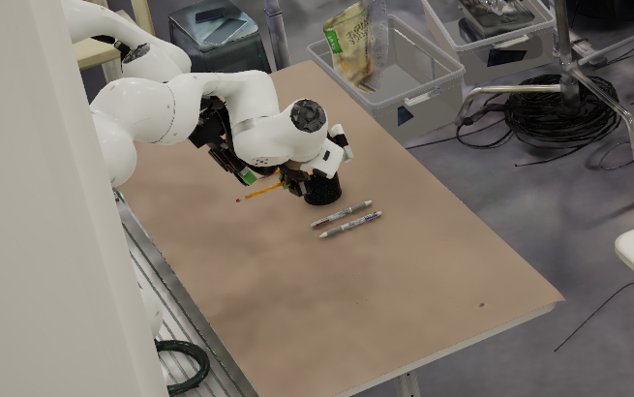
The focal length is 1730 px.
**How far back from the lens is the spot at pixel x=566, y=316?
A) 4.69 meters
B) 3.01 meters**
A

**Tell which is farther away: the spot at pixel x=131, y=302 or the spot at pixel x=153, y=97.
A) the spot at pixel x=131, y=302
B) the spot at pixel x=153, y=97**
B

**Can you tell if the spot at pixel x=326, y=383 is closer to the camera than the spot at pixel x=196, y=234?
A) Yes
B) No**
A

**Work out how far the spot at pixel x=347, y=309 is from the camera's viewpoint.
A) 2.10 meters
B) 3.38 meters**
B

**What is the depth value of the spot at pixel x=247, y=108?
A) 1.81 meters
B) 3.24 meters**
B

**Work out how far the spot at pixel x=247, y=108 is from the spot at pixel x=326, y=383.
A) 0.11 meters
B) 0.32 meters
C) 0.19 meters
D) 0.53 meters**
D

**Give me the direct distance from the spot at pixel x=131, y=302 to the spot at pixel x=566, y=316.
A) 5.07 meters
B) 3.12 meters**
B

